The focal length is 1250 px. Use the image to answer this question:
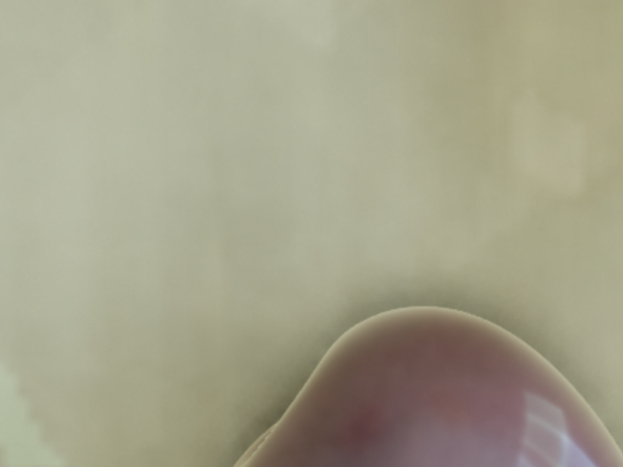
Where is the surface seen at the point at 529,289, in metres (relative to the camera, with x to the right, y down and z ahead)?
(0.029, 0.007, 0.164)

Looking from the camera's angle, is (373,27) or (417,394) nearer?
(417,394)

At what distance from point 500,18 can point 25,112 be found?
6.1 centimetres

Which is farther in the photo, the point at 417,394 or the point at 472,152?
the point at 472,152

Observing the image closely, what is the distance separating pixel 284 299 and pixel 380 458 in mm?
44

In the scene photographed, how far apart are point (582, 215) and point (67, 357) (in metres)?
0.072

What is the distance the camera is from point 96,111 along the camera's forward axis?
161 millimetres

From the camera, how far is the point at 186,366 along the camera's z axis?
171mm

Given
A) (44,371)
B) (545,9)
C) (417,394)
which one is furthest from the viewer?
(44,371)

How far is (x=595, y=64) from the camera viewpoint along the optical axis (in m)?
0.154

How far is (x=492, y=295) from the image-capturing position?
0.165 meters

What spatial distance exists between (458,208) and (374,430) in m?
0.042

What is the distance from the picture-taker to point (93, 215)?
165mm

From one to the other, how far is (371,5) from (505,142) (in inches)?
0.95

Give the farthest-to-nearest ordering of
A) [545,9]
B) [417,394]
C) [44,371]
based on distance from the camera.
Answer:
1. [44,371]
2. [545,9]
3. [417,394]

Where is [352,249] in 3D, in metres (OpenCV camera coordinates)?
(0.005, 0.002, 0.164)

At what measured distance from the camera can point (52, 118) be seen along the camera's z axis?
16.1 cm

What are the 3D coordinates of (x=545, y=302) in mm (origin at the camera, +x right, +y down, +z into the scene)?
(31, 9, 165)

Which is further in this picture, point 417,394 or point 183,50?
point 183,50

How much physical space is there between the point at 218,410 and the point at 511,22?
0.066m

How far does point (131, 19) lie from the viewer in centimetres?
15.7

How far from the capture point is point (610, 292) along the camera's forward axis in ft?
0.537

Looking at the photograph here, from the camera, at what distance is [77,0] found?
0.513 ft
